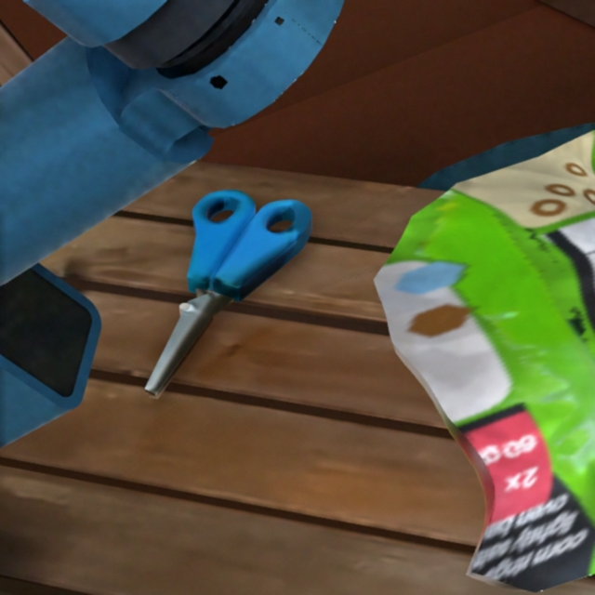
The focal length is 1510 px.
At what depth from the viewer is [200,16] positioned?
1.178 feet

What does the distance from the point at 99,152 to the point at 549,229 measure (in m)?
0.237

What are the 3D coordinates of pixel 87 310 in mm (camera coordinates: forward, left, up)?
(518, 72, -4)

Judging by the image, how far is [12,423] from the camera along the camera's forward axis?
50.0cm

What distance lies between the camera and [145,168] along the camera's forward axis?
15.98 inches

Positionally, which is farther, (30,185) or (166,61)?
(30,185)

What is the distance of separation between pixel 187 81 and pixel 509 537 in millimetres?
227

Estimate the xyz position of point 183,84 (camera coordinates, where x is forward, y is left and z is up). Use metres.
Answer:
(0.377, 0.028, 0.053)

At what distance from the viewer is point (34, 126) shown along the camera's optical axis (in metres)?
0.407

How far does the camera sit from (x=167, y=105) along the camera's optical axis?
394 mm

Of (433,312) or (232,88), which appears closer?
(232,88)

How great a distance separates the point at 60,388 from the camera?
0.494 metres

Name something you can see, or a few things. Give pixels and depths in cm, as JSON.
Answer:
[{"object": "blue scissors", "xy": [231, 245], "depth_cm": 72.4}]

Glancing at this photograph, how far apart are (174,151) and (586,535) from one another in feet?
0.731

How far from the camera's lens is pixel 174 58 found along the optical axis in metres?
0.375

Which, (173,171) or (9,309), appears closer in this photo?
(173,171)

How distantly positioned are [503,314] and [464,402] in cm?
4.0

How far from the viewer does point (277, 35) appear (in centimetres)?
36.8
